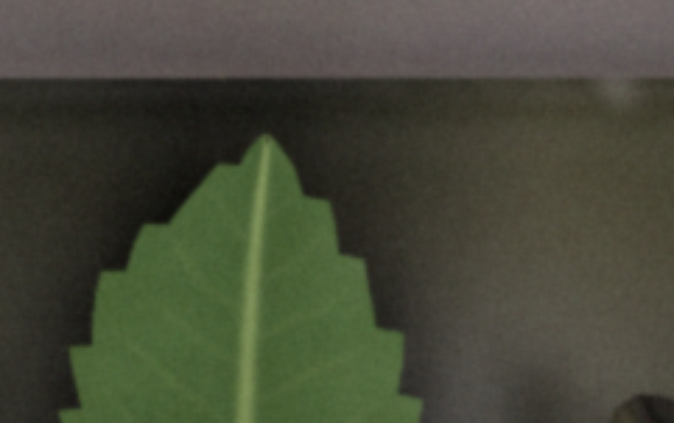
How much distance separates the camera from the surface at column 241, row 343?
~15.4 cm
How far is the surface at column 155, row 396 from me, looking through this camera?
~14.4 cm
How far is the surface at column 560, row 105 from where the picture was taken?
~16.1 cm
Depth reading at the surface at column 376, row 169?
~15.9 cm
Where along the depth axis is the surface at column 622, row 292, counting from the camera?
~15.7 cm
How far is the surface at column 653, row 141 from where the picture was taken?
~16.0 cm
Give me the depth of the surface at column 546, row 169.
~16.0 cm
